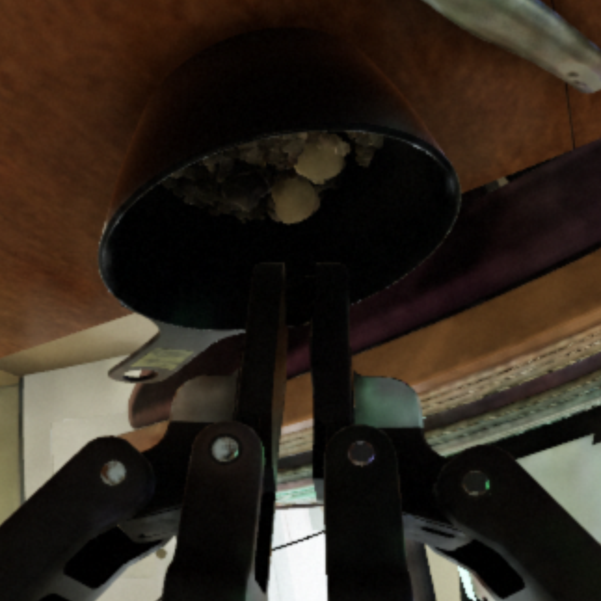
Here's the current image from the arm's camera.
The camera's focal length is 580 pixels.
Looking through the camera, the spot at (58, 324) is about 25.4 cm away.
The spot at (267, 28) is at a depth of 11.5 cm.
The photo places the spot at (360, 361) at a depth of 33.1 cm.
The camera's distance to the spot at (590, 207) comes out to 26.8 cm.
For the spot at (160, 337) versus the spot at (315, 129), closer to the camera is the spot at (315, 129).
The estimated depth of the spot at (551, 376) from the camera is 27.7 cm.
